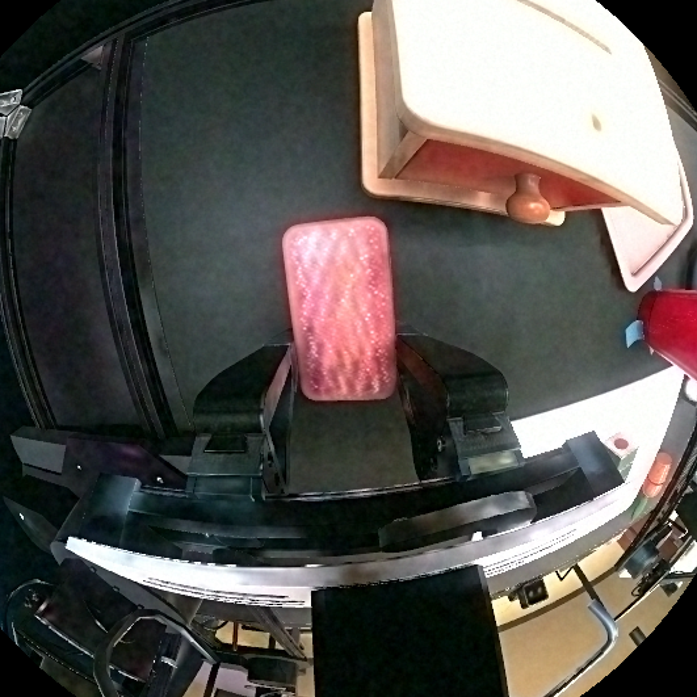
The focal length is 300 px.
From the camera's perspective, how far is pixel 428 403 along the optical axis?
11.6 centimetres

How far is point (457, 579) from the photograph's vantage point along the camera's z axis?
0.033 metres

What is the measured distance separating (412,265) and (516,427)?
15.4 cm

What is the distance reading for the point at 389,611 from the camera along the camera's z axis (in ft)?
0.098

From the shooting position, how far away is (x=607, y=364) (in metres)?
0.216

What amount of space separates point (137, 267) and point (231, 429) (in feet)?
0.548

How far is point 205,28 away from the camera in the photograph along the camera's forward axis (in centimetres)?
10.9

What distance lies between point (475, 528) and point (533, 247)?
20.1cm

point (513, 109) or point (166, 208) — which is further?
point (166, 208)

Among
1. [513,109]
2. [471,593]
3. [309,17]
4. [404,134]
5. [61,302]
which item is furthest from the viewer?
[61,302]

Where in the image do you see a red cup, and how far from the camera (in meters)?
(663,326), 0.165 meters

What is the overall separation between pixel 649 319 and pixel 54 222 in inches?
21.21

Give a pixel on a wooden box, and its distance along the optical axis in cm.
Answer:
(504, 100), 5.6 cm

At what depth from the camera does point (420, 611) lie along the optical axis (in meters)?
0.030

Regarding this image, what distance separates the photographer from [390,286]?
114 mm

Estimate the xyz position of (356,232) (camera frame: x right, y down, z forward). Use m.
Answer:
(0.003, -0.044, 0.109)

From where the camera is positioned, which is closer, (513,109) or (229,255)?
(513,109)

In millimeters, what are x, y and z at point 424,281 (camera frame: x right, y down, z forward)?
(48, -42, 182)

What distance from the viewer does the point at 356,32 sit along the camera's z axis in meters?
0.124
